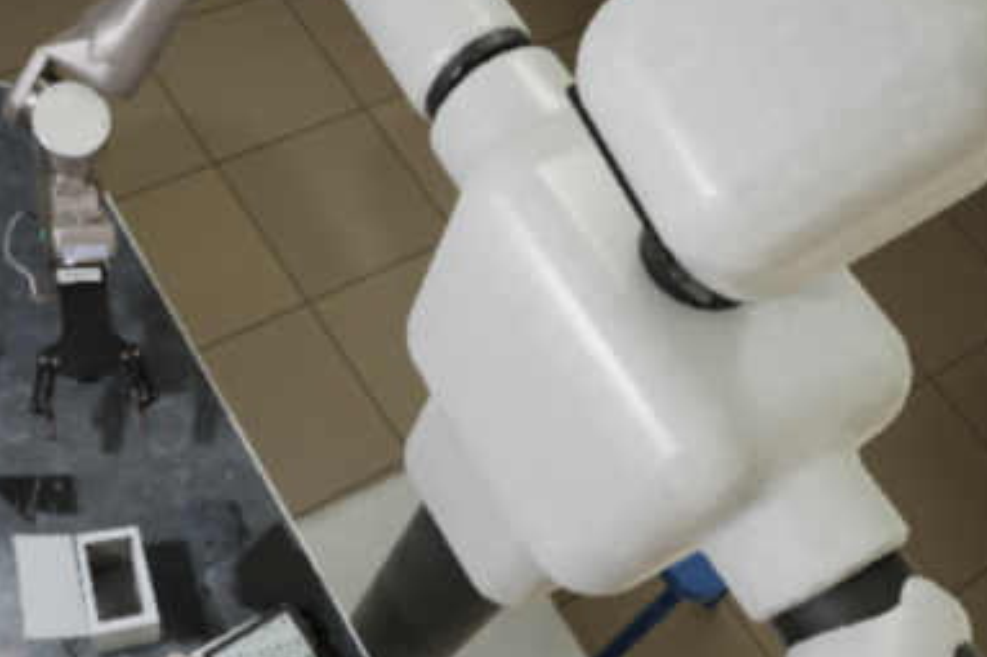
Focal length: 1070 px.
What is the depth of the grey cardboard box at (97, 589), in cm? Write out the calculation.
Physical span ≈ 10.8 cm
Edges: (20, 599), (149, 584)
Apparent span = √((149 − 20)² + (599 − 584)²) = 130 px
Distance from the camera = focal length × physical span / apparent span = 1070 × 10.8 / 130 = 88.9 cm
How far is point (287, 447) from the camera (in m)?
1.90
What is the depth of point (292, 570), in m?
1.02
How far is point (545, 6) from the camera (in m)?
2.48
